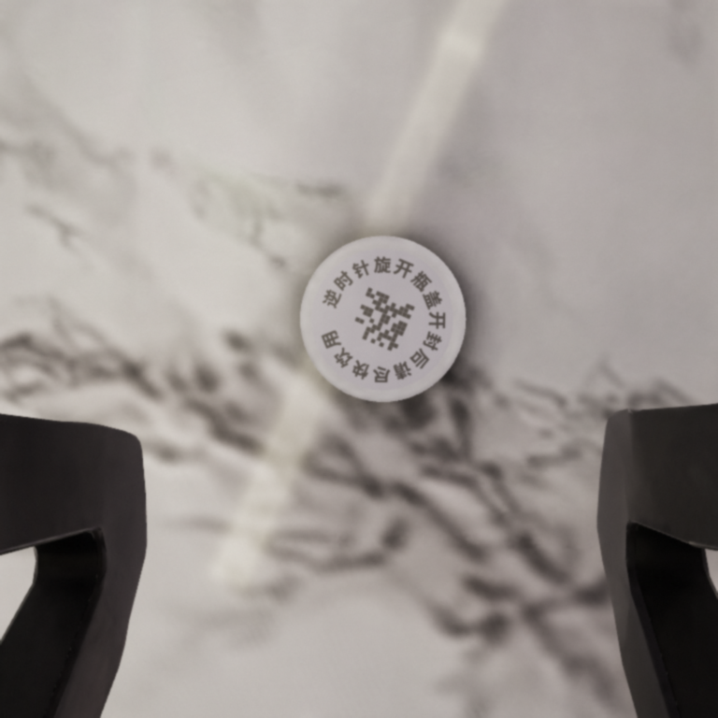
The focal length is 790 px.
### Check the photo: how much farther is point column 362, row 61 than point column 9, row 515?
91mm.

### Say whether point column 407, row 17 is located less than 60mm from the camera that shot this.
No.

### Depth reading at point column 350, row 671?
157mm.

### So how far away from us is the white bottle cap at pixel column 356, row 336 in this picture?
140mm.

